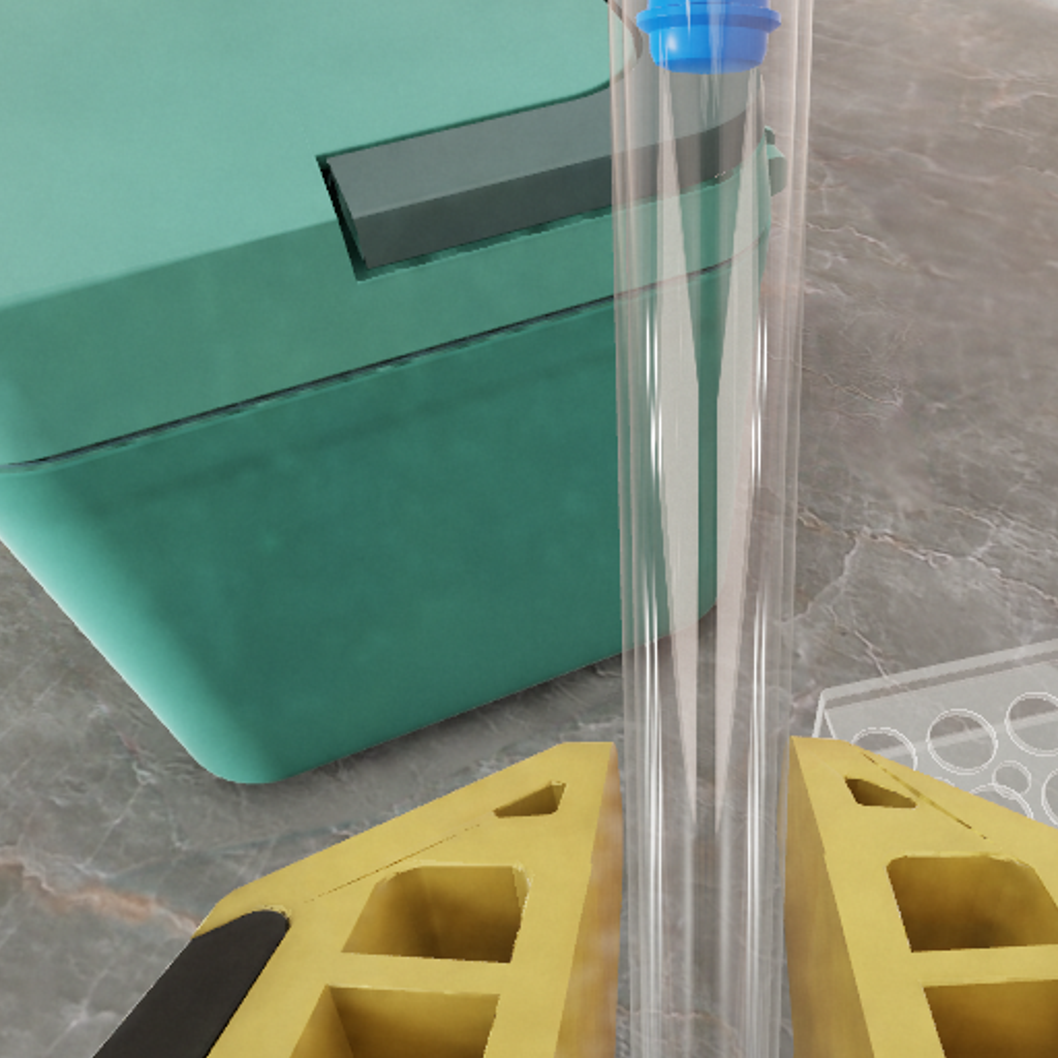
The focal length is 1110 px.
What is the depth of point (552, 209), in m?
0.180
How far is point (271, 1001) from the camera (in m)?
0.064
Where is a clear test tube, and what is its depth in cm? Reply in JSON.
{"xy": [726, 81], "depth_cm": 7.4}
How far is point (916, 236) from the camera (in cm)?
41.2
